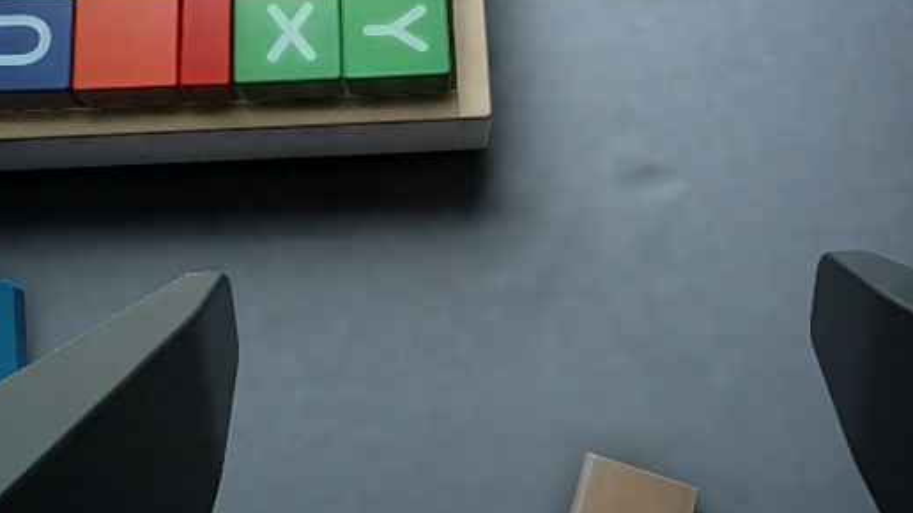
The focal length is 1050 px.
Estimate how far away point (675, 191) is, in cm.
31.1
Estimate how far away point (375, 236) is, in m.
0.31
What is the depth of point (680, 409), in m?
0.30
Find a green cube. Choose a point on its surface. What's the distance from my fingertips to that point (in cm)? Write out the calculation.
Where the fingertips would meet: at (521, 310), depth ≈ 11.0 cm
Green cube: at (404, 22), depth ≈ 28.7 cm
Ahead = object depth − fingertip depth = 28.7 − 11.0 = 17.7 cm
Right of the fingertips ≈ -1.3 cm
Down from the fingertips ≈ -6.4 cm
Distance = √(ahead² + right² + down²) = √(17.7² + (-1.3)² + (-6.4)²) = 18.9 cm
